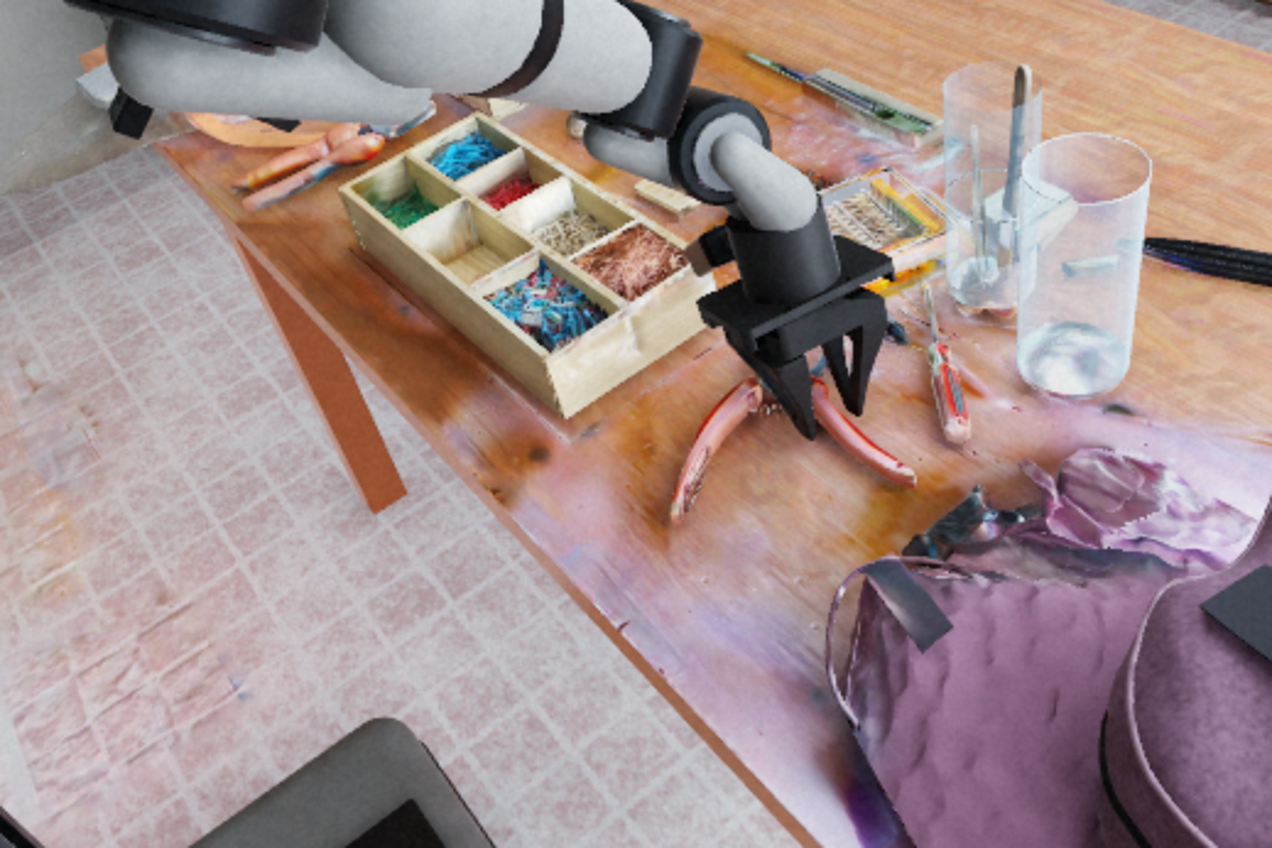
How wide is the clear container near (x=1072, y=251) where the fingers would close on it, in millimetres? 64
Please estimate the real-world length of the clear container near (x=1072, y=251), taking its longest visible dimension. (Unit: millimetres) 159
